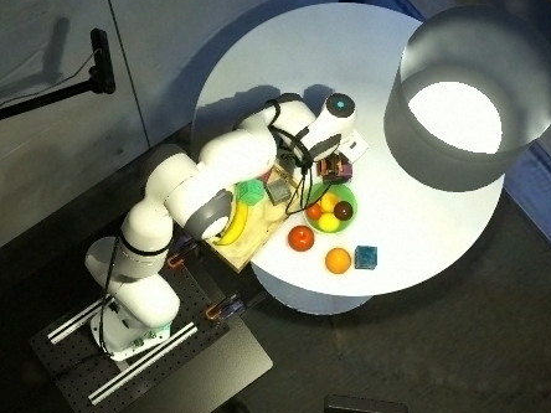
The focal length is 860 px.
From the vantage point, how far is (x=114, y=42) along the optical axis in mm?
2712

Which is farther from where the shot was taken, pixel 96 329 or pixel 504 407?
pixel 504 407

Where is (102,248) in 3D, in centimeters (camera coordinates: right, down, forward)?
(-39.2, 9.6, 193.9)

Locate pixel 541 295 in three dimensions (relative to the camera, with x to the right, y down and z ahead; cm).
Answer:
(106.8, 35.9, 345.2)

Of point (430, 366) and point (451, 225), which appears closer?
point (451, 225)

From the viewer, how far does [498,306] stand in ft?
11.260

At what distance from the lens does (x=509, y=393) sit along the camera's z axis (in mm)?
3327

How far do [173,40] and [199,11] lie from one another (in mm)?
137

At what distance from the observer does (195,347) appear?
2.302 meters

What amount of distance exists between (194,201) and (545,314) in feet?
7.107

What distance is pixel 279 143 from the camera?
2385 millimetres

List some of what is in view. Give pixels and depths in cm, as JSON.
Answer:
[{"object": "red toy tomato", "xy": [303, 237], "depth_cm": 231.3}, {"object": "grey block", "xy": [276, 194], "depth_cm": 236.3}, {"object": "blue block", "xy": [361, 262], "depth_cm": 231.6}, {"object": "yellow rounded toy", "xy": [331, 223], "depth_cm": 234.4}, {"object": "green block", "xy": [253, 196], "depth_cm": 234.5}, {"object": "orange sphere", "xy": [334, 261], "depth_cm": 229.7}]

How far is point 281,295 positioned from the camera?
3.406 metres

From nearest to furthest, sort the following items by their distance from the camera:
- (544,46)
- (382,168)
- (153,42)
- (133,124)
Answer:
(544,46) → (382,168) → (153,42) → (133,124)

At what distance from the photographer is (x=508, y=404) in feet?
10.872

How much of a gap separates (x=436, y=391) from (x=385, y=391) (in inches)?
7.77

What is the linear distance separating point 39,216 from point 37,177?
0.332 m

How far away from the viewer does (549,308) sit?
3437mm
